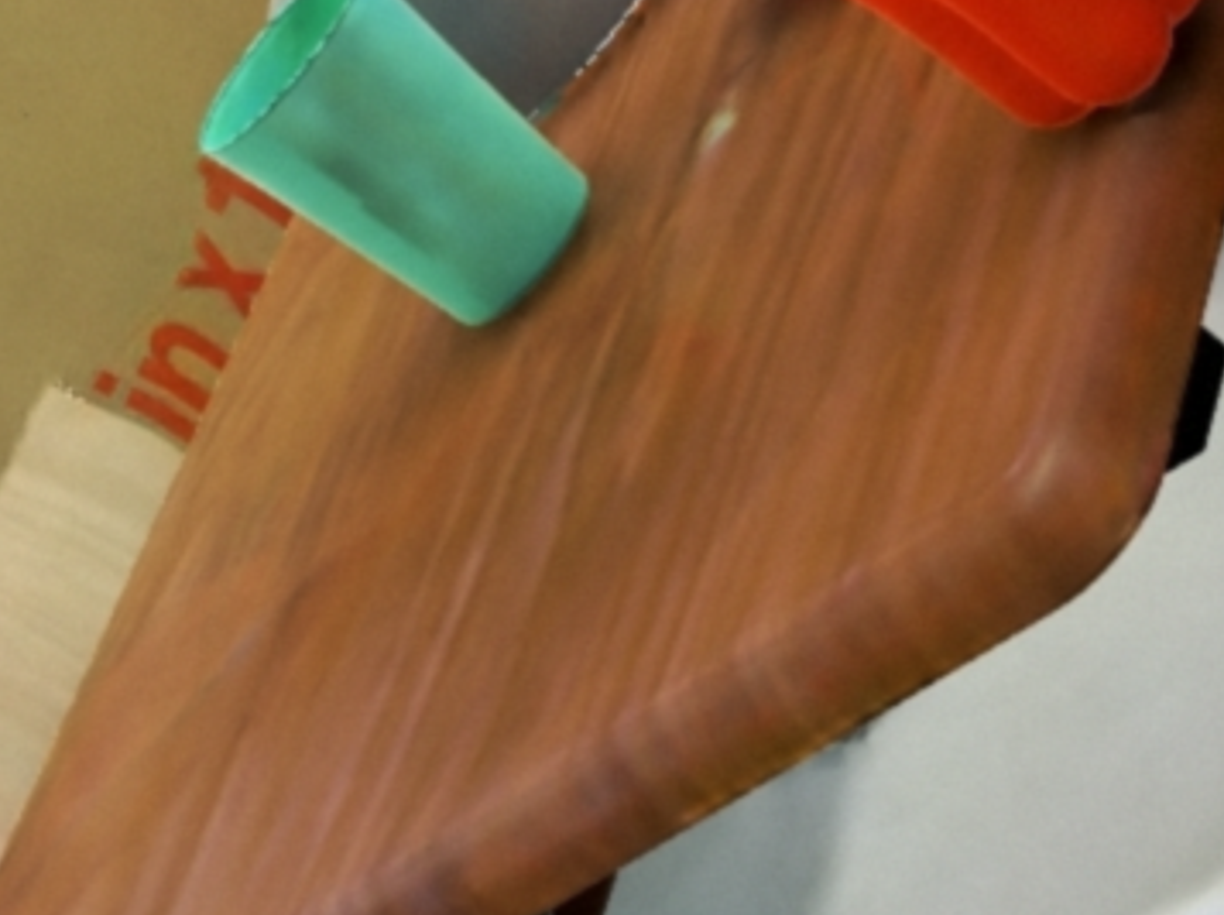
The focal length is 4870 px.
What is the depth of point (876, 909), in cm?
248.5
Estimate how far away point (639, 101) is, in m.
0.991
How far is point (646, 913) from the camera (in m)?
2.719
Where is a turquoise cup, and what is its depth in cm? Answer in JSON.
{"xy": [444, 145], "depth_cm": 95.4}
